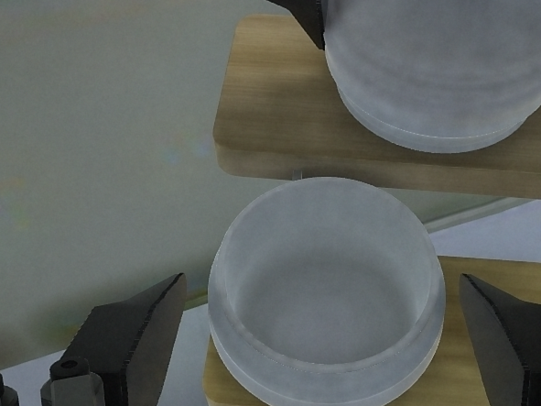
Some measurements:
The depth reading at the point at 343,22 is 0.170 m.
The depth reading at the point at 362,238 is 0.209 m.
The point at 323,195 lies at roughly 0.197 m from the camera.
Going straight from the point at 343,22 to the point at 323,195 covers 0.048 m.
